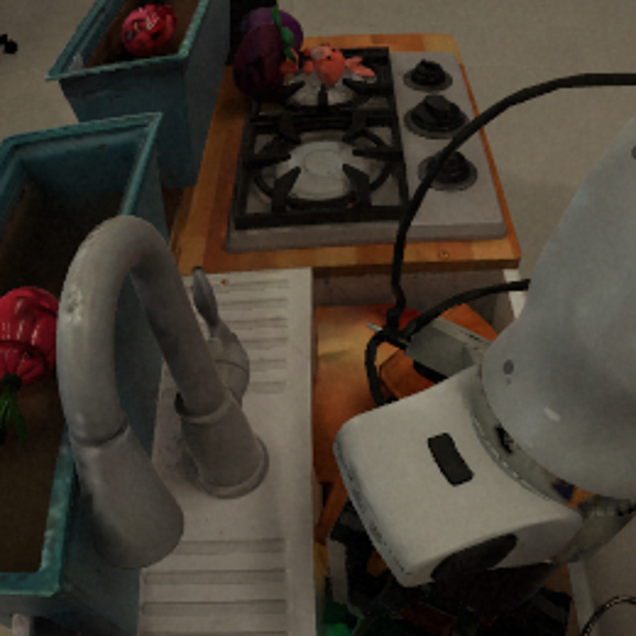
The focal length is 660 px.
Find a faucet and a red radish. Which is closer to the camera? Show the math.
Faucet: at (228, 443), depth ≈ 34.0 cm
Red radish: at (138, 33), depth ≈ 41.0 cm
Compare the depths: 34.0 < 41.0
Closer: faucet
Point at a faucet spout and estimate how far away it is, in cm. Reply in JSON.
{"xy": [133, 500], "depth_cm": 20.6}
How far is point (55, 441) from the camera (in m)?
0.253
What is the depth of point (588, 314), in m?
0.188
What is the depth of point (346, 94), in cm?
58.7
